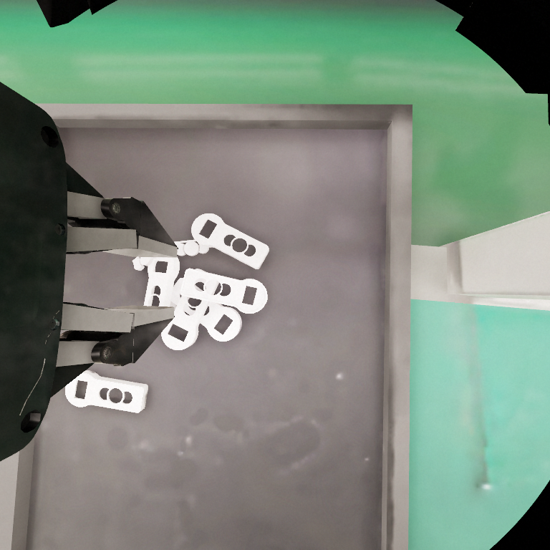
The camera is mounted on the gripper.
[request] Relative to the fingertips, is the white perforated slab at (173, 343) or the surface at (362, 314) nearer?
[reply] white perforated slab at (173, 343)
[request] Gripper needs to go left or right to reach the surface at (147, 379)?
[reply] left
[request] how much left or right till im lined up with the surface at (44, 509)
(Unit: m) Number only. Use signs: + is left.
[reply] 0.104
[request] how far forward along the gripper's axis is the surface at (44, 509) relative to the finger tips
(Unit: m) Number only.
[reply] 0.043
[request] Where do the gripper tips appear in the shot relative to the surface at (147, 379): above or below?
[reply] above
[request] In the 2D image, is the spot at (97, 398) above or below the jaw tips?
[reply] below
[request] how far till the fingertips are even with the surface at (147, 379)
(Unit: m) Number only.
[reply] 0.046
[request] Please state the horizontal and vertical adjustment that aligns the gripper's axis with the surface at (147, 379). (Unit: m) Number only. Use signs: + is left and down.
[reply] 0.029, 0.071
